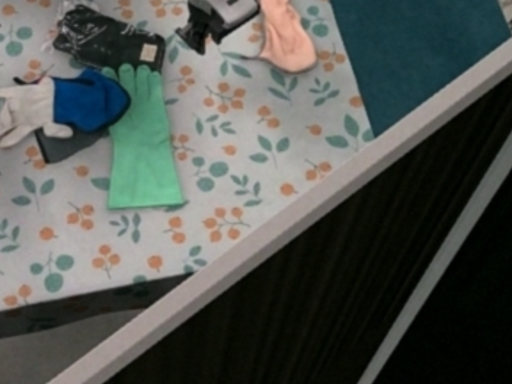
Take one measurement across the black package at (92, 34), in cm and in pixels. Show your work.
Real size ≈ 22.3 cm
Edge pixels: (54, 21), (163, 59)
Size in pixels = √((163 - 54)² + (59 - 21)²) = 115 px
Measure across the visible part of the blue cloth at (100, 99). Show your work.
Real size ≈ 14.1 cm
Edge pixels: (54, 106), (130, 96)
Size in pixels = √((130 - 54)² + (106 - 96)²) = 77 px
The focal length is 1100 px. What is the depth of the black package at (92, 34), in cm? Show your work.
Distance from the camera = focal length × real size / size in pixels = 1100 × 22.3 / 115 = 213.3 cm
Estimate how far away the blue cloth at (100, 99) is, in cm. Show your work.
Distance from the camera = focal length × real size / size in pixels = 1100 × 14.1 / 77 = 201.4 cm
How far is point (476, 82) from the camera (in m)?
0.860
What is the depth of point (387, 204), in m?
0.984
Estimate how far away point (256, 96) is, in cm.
202.7
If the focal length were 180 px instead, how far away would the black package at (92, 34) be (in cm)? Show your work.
Distance from the camera = focal length × real size / size in pixels = 180 × 22.3 / 115 = 34.9 cm
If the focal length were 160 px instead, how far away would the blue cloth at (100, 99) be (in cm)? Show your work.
Distance from the camera = focal length × real size / size in pixels = 160 × 14.1 / 77 = 29.3 cm
